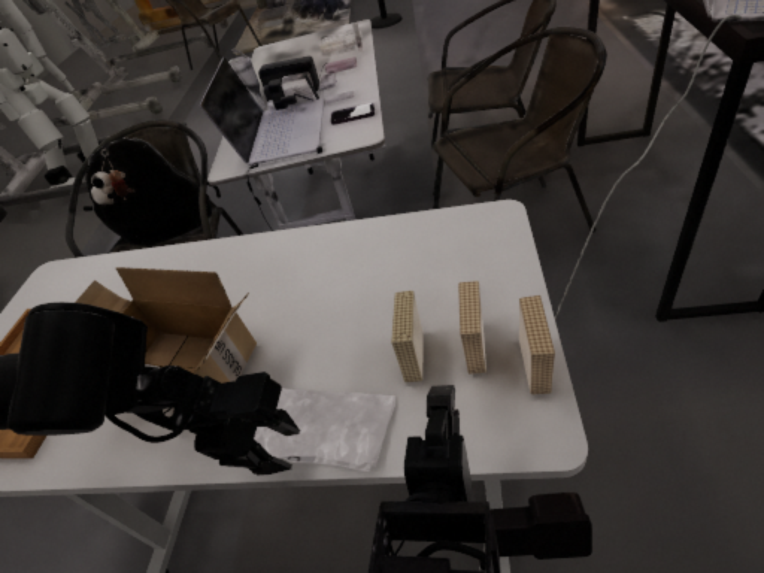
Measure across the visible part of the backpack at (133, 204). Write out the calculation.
Actual span ≈ 34.4 cm
Endpoints: (112, 230), (169, 162)
Apparent span = √((169 − 112)² + (230 − 162)²) = 89 px
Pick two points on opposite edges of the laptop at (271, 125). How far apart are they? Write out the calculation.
Actual span ≈ 38.4 cm
Endpoints: (203, 96), (322, 147)
Apparent span = √((322 − 203)² + (147 − 96)²) = 129 px
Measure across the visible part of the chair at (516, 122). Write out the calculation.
Actual span ≈ 52.4 cm
Endpoints: (441, 116), (578, 127)
Apparent span = √((578 − 441)² + (127 − 116)²) = 137 px
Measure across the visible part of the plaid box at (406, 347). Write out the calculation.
Actual span ≈ 14.0 cm
Endpoints: (405, 381), (408, 291)
Apparent span = √((408 − 405)² + (381 − 291)²) = 90 px
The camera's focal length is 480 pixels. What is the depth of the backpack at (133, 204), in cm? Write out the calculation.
Depth = focal length × actual span ÷ apparent span = 480 × 34.4 ÷ 89 = 185.5 cm
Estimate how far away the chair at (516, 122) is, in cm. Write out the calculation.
Depth = focal length × actual span ÷ apparent span = 480 × 52.4 ÷ 137 = 183.6 cm
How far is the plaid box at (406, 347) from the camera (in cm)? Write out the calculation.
Depth = focal length × actual span ÷ apparent span = 480 × 14.0 ÷ 90 = 74.7 cm
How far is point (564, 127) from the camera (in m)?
1.757
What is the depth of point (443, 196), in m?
2.385
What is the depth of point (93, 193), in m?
1.662
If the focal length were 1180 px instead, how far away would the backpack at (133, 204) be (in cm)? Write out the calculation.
Depth = focal length × actual span ÷ apparent span = 1180 × 34.4 ÷ 89 = 456.1 cm
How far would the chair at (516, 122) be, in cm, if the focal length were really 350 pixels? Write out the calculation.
Depth = focal length × actual span ÷ apparent span = 350 × 52.4 ÷ 137 = 133.9 cm
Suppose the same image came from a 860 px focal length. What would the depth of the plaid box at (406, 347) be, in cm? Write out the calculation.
Depth = focal length × actual span ÷ apparent span = 860 × 14.0 ÷ 90 = 133.8 cm
